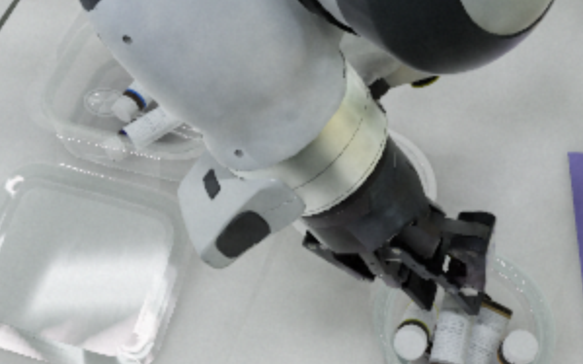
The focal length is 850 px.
- the spot at pixel [377, 162] distance from viewpoint (centimetres): 46.5
- the spot at pixel [14, 45] camera distance (centimetres): 84.2
- the spot at pixel [426, 28] camera depth (centimetres): 33.3
- the spot at pixel [141, 104] depth from viewpoint (centimetres): 77.1
- distance from camera to the spot at pixel [476, 182] (centimetres): 74.0
- d(the spot at pixel [14, 45], the spot at pixel [346, 357]) (centimetres): 46.0
